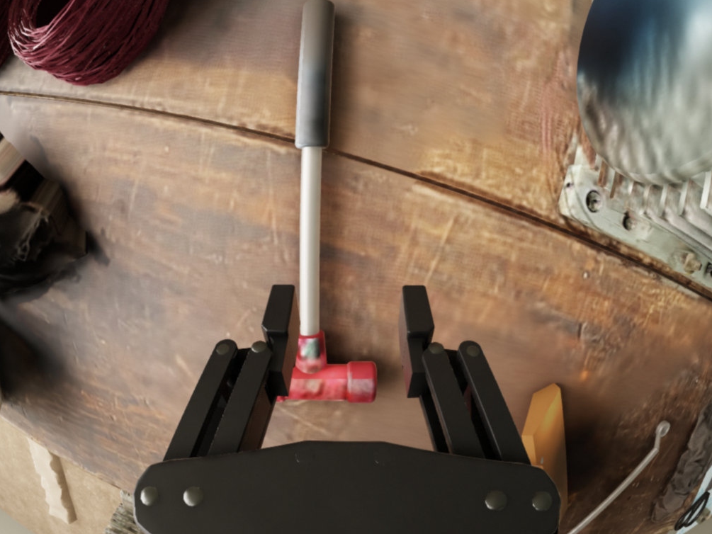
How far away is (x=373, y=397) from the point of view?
0.803ft

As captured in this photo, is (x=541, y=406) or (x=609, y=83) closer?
(x=609, y=83)

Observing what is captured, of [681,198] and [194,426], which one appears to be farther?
[681,198]

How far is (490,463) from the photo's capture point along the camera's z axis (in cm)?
6.4

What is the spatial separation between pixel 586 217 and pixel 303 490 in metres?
0.271

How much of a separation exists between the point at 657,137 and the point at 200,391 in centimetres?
23.2

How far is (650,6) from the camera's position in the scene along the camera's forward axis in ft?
0.436

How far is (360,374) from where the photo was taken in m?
0.245

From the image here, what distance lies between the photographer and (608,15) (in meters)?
0.175

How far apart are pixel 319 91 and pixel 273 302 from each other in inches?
6.60

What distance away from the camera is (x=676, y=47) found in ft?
0.390

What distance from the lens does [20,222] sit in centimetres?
20.1

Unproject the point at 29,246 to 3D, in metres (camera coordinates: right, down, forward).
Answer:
(-0.262, -0.017, 0.210)

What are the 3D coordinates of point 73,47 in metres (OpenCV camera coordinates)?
(-0.199, -0.155, 0.168)

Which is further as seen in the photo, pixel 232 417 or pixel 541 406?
pixel 541 406

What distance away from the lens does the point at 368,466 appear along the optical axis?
0.065 m

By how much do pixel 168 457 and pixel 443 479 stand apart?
2.39 inches
